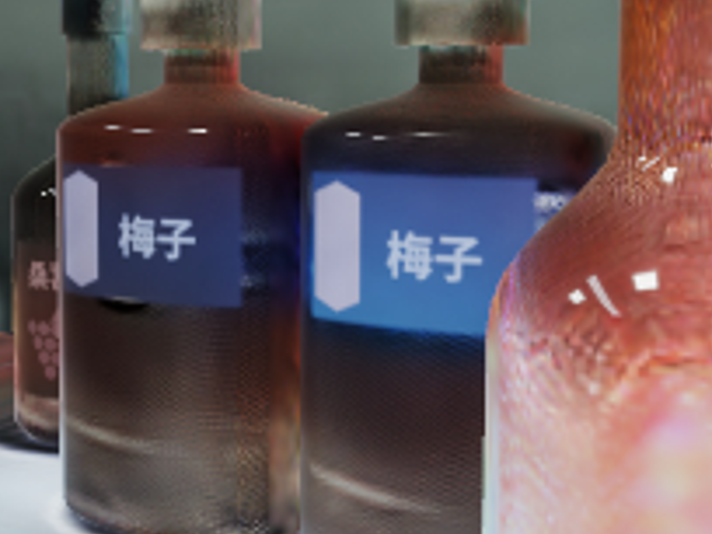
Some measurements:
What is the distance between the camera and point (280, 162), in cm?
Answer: 38.7 cm
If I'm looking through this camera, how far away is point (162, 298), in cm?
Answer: 39.0 cm
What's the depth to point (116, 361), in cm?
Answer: 39.9 cm
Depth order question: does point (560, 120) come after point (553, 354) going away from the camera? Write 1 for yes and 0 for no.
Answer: 1
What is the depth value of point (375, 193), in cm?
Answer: 35.7 cm
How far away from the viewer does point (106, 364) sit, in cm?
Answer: 40.1 cm
